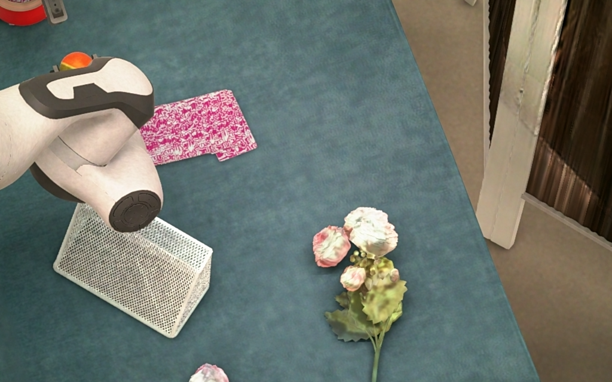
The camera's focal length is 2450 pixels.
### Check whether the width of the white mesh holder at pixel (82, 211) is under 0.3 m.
Yep.

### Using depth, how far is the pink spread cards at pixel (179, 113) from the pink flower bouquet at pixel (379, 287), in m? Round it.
0.4

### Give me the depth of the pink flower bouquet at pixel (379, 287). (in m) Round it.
3.3

